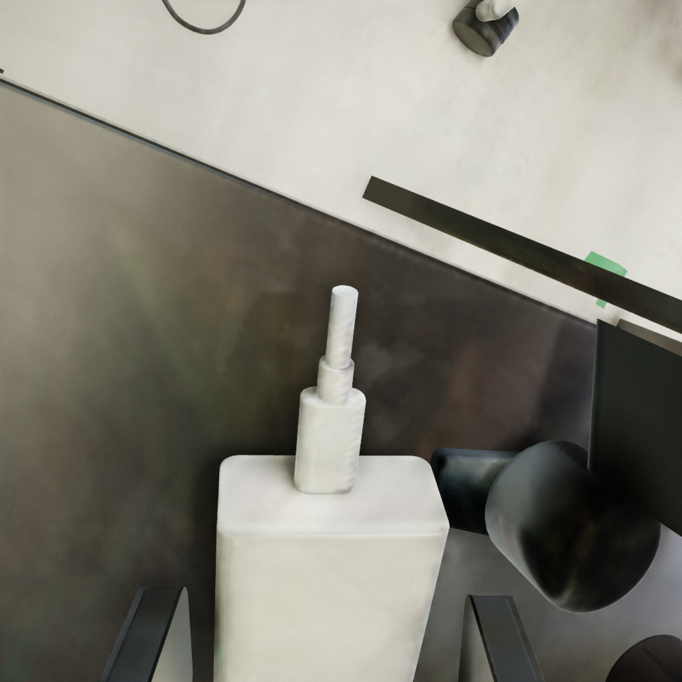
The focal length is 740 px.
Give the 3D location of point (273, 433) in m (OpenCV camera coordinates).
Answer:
(-0.013, 0.018, 0.142)

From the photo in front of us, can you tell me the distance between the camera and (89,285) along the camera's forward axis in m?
0.123

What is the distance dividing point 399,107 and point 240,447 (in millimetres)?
859

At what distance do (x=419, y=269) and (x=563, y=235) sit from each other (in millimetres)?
985

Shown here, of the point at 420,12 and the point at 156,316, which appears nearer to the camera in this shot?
the point at 156,316

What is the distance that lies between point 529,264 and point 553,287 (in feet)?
0.956

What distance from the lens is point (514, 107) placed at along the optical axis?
98.2 centimetres

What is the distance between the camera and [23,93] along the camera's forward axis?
112mm

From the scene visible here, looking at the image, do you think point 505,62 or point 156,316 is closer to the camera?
point 156,316

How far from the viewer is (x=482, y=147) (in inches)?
38.80

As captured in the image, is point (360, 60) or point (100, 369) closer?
point (100, 369)

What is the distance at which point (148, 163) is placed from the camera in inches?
4.73

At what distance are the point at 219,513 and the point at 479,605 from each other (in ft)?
0.143

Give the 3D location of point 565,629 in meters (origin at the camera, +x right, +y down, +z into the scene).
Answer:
(0.056, 0.072, 0.184)

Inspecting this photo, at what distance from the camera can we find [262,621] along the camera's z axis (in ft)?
0.402

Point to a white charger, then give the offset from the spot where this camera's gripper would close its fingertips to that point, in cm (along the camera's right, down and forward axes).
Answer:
(347,557), offset (0.4, -1.5, -0.8)

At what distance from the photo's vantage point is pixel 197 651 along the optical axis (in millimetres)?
152

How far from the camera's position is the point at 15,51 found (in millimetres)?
786
